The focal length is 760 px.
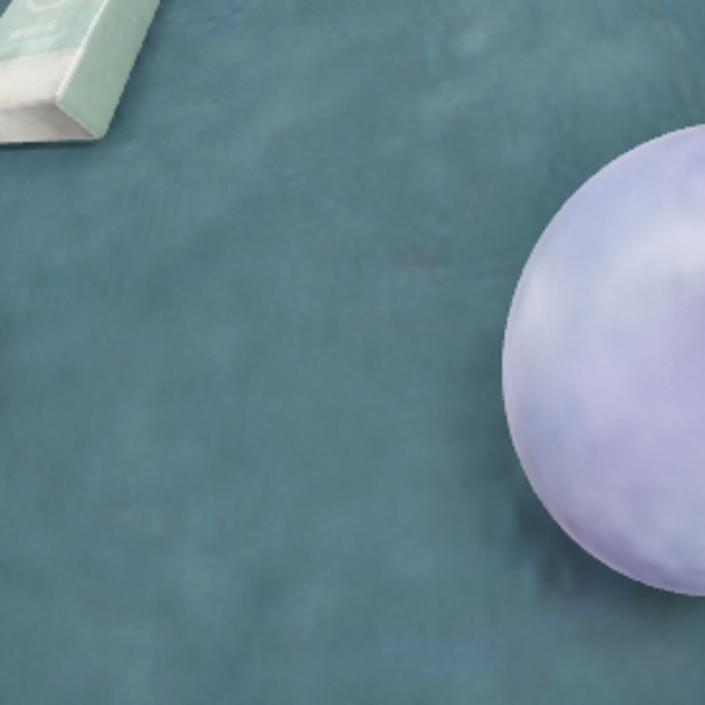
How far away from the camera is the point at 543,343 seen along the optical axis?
0.08 meters

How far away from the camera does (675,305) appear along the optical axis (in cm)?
7.1

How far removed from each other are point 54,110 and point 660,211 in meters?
0.17

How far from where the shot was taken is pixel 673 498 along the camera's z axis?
2.87 inches

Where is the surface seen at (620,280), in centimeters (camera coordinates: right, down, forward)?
(2.8, -0.7, 7.6)

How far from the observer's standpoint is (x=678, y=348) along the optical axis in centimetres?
7.0

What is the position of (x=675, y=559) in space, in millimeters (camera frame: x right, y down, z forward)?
(35, 24, 78)

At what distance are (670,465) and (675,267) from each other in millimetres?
20

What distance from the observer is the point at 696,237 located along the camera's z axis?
71 millimetres

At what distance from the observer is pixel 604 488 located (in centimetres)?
7.9

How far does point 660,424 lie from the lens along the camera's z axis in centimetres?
7.2

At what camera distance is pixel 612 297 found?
7.6cm

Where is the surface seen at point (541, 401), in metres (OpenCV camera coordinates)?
(0.021, 0.006, 0.085)

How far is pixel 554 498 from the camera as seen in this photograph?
0.09 metres
